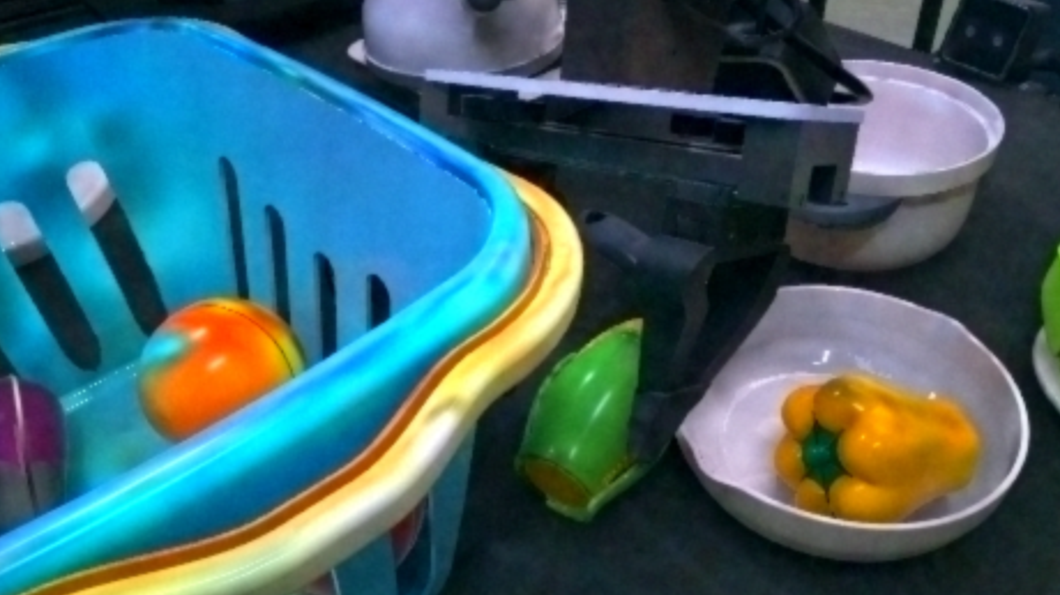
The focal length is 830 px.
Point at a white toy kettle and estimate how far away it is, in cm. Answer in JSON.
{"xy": [510, 3], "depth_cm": 46.4}
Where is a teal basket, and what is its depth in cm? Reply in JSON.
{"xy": [190, 584], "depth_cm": 12.5}
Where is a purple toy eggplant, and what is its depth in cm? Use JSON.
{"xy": [24, 420], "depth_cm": 29.3}
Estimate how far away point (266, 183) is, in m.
0.299
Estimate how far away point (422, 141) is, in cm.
22.2
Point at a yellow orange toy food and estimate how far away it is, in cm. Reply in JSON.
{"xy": [895, 462], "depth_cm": 24.1}
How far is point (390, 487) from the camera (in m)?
0.140
